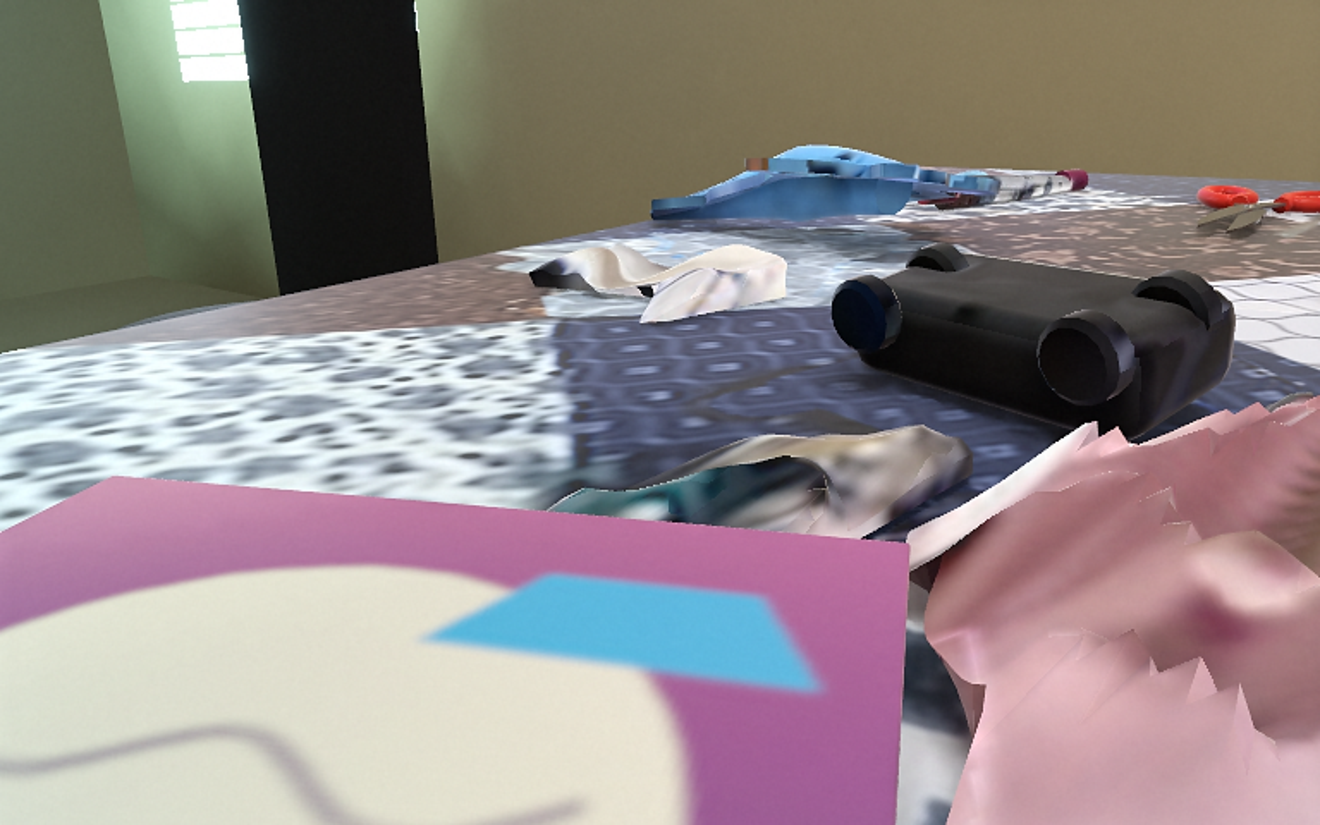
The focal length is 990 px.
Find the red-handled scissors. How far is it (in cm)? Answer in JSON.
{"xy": [1234, 196], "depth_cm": 60.9}
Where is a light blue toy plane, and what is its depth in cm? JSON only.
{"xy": [784, 184], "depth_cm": 52.7}
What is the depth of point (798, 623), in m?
0.122
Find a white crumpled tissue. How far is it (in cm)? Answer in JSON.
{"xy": [746, 268], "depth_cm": 39.1}
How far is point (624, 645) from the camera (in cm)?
11.8
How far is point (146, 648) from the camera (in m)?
0.120
